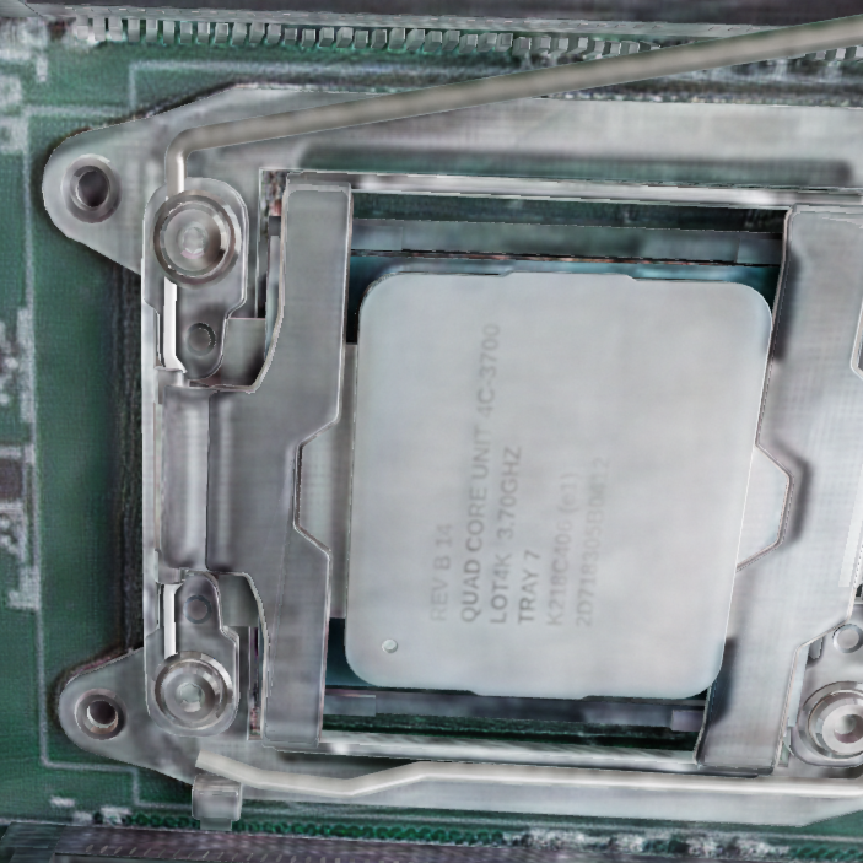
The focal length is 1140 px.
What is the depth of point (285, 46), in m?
0.110
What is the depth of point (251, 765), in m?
0.130
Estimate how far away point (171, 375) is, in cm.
11.4
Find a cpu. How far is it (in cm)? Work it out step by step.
Location: (511, 541)
Endpoints: (300, 473), (785, 486)
Size in the image = √((785 - 300)² + (486 - 473)²) = 485 px
Real size ≈ 4.9 cm
Distance from the camera = focal length × real size / size in the image = 1140 × 4.9 / 485 = 11.5 cm
